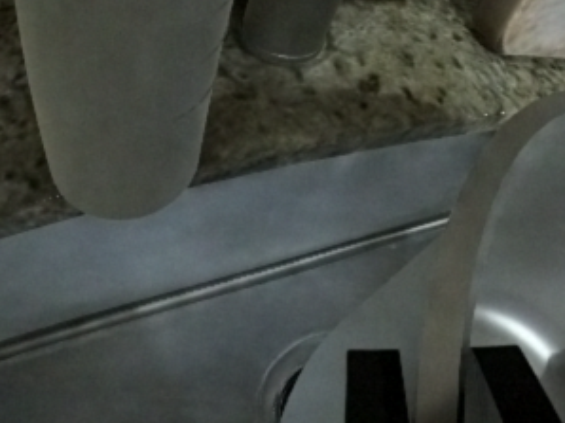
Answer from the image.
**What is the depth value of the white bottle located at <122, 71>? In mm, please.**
About 113 millimeters.

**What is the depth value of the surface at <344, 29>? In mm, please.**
About 268 millimeters.

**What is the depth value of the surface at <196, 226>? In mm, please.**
About 254 millimeters.

